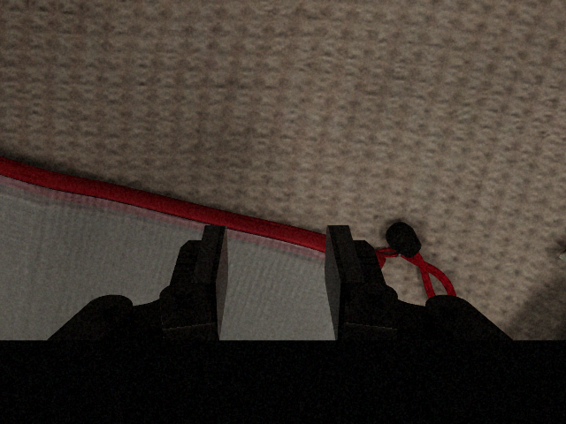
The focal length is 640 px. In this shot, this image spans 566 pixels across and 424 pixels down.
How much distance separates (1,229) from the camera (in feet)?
0.967

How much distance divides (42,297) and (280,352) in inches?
11.46

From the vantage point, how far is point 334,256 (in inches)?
7.37

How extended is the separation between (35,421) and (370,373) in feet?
0.067

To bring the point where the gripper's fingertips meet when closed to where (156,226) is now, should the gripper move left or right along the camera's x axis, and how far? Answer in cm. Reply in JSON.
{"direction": "left", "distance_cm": 5.8}

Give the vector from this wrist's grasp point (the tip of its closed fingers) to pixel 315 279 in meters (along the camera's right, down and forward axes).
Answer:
(0.018, 0.018, 0.110)

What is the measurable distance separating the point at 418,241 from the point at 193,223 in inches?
4.23

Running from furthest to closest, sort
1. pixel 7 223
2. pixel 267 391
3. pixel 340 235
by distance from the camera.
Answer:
1. pixel 7 223
2. pixel 340 235
3. pixel 267 391

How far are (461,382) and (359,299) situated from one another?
4.93 inches

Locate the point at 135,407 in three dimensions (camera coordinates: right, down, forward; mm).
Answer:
(-9, 12, 38)

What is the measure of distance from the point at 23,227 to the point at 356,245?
0.559ft

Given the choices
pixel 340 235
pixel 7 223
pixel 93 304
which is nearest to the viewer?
pixel 93 304

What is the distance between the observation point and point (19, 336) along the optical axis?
0.315 meters

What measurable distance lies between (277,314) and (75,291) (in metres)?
0.100

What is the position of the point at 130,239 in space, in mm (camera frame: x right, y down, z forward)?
(-72, 13, 302)

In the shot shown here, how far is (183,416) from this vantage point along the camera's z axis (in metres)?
0.038

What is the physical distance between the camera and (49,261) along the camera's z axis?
0.301 m

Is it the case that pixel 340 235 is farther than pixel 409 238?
No

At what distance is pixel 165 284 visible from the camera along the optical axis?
1.024ft

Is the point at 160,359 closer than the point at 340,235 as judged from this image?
Yes

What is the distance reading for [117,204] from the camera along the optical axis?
11.58 inches

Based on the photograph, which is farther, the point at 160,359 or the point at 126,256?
the point at 126,256

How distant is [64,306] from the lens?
0.312 meters

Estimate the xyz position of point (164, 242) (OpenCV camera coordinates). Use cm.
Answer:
(-5.6, 1.5, 30.3)

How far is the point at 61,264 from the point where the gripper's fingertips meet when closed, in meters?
0.141

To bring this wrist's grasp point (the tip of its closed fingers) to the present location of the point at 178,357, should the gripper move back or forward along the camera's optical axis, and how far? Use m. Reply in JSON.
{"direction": "back", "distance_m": 0.164}

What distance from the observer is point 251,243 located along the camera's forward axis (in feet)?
1.005
